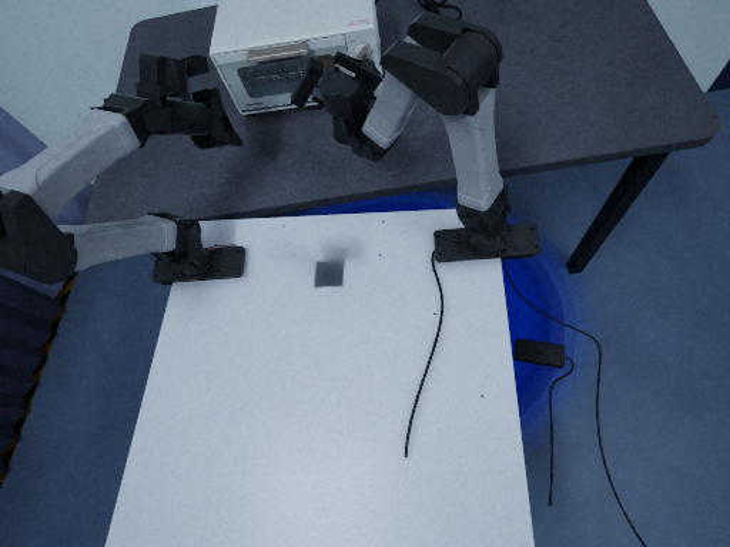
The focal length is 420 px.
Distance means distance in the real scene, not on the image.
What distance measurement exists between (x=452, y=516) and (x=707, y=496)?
3.551 ft

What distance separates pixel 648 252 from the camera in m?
1.57

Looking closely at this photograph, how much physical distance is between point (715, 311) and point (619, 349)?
35.7 cm

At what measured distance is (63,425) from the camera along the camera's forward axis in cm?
161.3

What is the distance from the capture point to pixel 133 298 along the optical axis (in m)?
1.81

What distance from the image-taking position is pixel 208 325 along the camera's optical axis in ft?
2.79

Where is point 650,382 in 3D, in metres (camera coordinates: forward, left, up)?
(1.386, -0.935, -0.357)

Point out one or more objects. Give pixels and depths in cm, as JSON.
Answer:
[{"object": "black power brick", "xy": [533, 349], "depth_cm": 144.5}]

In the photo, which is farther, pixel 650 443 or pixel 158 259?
pixel 650 443

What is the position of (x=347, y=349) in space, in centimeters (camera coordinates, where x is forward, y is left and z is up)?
(79.0, 3.3, -14.2)

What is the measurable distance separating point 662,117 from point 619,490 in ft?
3.48

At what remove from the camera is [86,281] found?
1883 mm

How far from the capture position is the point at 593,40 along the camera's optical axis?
1033 millimetres

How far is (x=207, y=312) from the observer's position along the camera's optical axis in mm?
864

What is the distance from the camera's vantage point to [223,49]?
35.50 inches

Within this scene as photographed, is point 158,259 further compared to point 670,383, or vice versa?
point 670,383

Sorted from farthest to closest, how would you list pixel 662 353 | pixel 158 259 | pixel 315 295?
pixel 662 353 > pixel 158 259 > pixel 315 295

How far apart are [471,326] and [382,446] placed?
26.2cm
